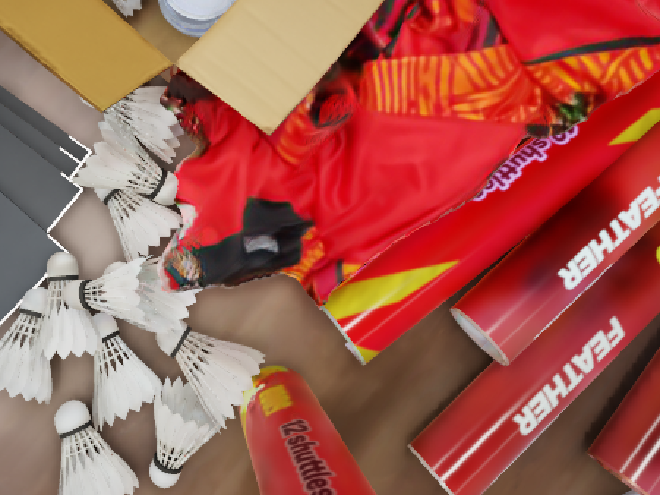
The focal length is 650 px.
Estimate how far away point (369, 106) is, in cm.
47.8
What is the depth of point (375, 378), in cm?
56.5
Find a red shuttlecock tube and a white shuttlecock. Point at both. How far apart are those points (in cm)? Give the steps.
Red shuttlecock tube: at (640, 185), depth ~ 52.7 cm
White shuttlecock: at (133, 380), depth ~ 50.6 cm
Difference across the image ~ 43.1 cm
Depth difference = 52.7 - 50.6 = 2.1 cm
Total distance = sqrt(difference across the image**2 + depth difference**2) = sqrt(43.1**2 + 2.1**2) = 43.2 cm
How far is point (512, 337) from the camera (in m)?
0.513
